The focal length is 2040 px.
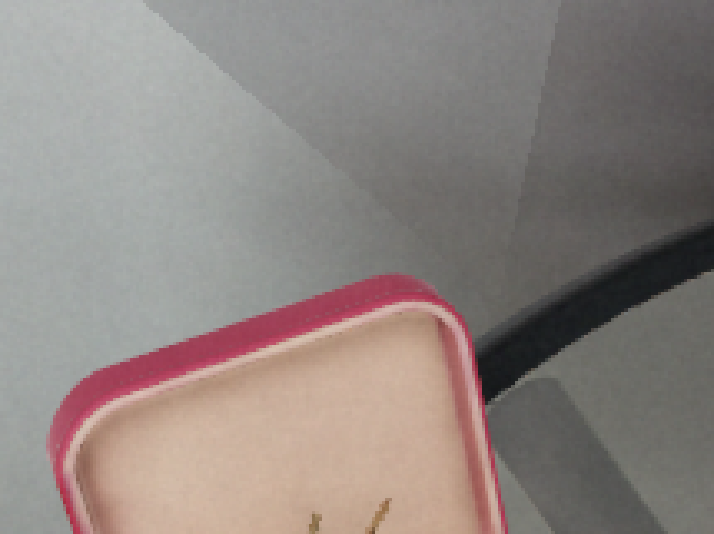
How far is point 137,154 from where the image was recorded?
0.852 m

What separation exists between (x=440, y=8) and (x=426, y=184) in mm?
109

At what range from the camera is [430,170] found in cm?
80.3

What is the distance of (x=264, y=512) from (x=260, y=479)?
1.0 cm

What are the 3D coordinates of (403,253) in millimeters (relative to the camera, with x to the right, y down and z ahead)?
(20, -6, 859)

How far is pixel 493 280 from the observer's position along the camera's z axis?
857mm

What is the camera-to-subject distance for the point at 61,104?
83.6cm

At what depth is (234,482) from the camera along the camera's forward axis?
534 mm

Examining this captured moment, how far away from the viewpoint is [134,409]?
517mm

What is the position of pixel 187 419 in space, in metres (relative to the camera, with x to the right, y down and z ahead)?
(-0.044, 0.039, 0.523)

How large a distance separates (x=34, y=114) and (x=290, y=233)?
0.388 feet

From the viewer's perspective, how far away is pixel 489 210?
2.672ft

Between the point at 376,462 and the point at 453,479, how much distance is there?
0.024 meters

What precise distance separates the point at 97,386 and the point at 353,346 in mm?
69

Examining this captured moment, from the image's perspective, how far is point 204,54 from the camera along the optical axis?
0.780m

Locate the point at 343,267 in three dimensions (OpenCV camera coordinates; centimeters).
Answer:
(-0.6, 0.0, 88.1)

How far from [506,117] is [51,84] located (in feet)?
0.627

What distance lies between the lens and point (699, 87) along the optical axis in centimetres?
71.5
